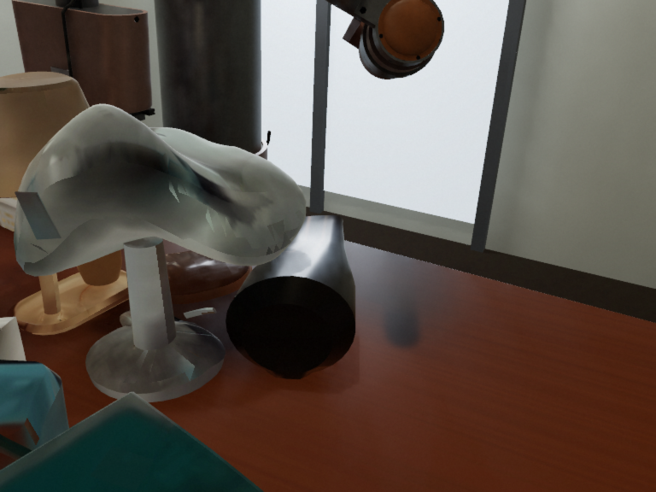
Straight-line distance, the point at (127, 159) to the point at (337, 288), in centimetres?
=> ~15.3 cm.
i need the depth for the point at (127, 159)
[centimetres]
=> ~35.7 cm.
When you look at this photo, can you tell me which of the two, the point at (337, 288) or the point at (168, 234), is positioned farther away from the camera that took it?
=> The point at (337, 288).
The point at (192, 451) and the point at (111, 124): which is further from the camera?
=> The point at (111, 124).
Out of the point at (76, 203) and the point at (304, 313), which is closer in?
=> The point at (76, 203).
